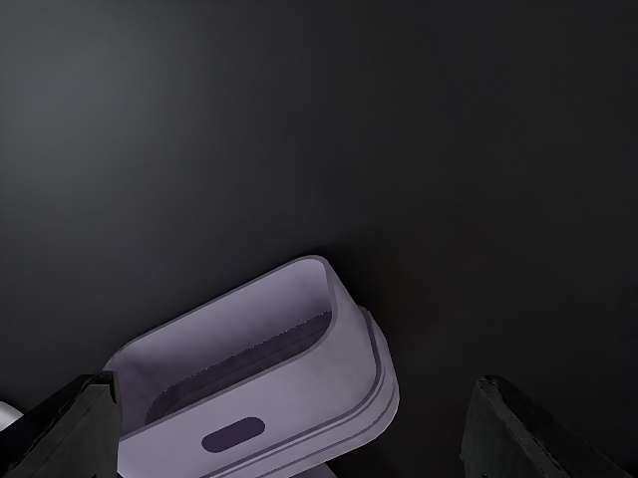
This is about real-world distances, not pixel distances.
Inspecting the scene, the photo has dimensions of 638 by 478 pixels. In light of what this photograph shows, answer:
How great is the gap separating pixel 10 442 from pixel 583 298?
0.549ft

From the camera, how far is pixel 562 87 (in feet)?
0.535

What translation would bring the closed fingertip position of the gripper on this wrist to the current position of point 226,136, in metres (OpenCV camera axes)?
(-0.018, -0.049, 0.064)

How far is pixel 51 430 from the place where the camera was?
0.253ft

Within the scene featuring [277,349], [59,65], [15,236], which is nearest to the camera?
[59,65]

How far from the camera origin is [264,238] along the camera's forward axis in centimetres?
17.8

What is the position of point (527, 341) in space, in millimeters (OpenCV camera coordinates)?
(63, 31, 206)

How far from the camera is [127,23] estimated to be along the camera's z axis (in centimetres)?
14.6

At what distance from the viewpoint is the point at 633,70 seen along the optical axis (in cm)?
16.3

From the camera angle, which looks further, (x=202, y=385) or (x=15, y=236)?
(x=202, y=385)

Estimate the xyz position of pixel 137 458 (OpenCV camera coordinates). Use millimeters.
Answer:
(-43, 52, 159)

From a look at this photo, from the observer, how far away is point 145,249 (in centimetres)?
17.6

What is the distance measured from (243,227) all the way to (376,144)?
40mm

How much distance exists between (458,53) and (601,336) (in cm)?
10.4

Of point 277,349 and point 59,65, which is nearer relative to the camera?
point 59,65

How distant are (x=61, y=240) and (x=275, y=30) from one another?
7.6cm

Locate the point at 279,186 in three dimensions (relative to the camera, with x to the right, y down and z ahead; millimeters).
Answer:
(-10, -13, 170)

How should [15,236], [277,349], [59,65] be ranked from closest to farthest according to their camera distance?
[59,65]
[15,236]
[277,349]

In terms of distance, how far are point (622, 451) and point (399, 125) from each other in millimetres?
152

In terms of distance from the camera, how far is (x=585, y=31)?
0.513 feet

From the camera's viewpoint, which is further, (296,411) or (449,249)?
(449,249)

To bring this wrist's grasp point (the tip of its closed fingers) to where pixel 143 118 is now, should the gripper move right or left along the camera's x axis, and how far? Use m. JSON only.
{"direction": "left", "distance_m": 0.037}

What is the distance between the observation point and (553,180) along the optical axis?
0.580 ft

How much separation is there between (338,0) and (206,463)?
111mm

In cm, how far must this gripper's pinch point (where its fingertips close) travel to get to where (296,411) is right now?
5.9

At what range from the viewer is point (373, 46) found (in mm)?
154

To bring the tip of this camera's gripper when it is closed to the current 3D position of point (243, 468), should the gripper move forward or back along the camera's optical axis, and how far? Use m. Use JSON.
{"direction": "forward", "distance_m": 0.063}
